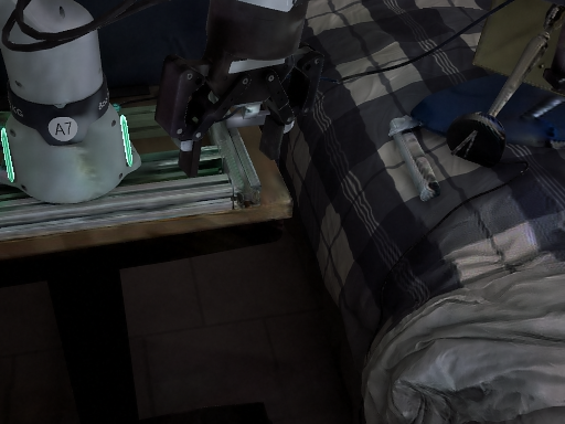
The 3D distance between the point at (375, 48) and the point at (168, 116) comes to 107 centimetres.
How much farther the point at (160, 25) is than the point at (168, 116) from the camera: 60 centimetres.
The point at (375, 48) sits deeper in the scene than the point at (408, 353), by 53 centimetres.
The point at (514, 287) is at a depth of 97 centimetres.
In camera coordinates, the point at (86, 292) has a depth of 100 centimetres.
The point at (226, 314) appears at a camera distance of 176 centimetres.
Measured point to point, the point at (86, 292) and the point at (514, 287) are 61 centimetres apart.
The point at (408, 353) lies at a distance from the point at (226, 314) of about 84 centimetres.
